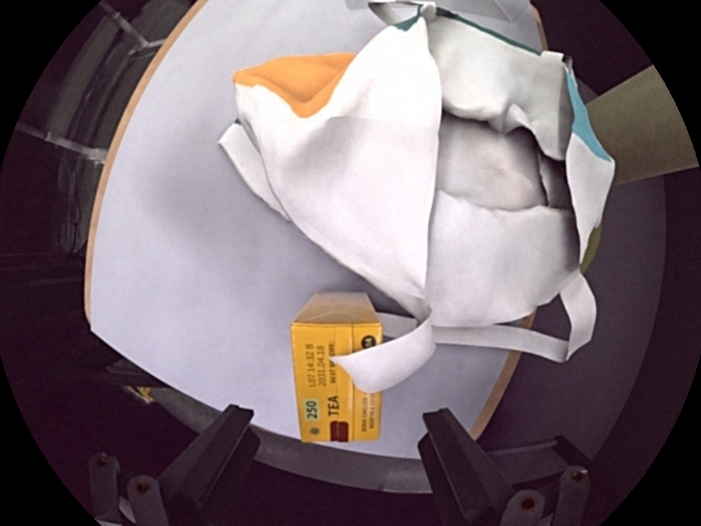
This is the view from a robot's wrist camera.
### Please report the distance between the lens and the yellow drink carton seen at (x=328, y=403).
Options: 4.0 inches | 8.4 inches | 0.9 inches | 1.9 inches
4.0 inches

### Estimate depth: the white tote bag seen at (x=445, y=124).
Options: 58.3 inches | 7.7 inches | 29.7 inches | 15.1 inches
7.7 inches

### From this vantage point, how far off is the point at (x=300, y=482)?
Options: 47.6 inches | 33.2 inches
33.2 inches

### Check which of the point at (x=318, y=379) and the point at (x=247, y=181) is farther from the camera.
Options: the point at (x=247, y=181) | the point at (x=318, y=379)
the point at (x=247, y=181)

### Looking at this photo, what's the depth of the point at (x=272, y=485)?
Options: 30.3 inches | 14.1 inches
30.3 inches

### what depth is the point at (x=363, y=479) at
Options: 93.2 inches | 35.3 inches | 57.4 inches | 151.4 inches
35.3 inches

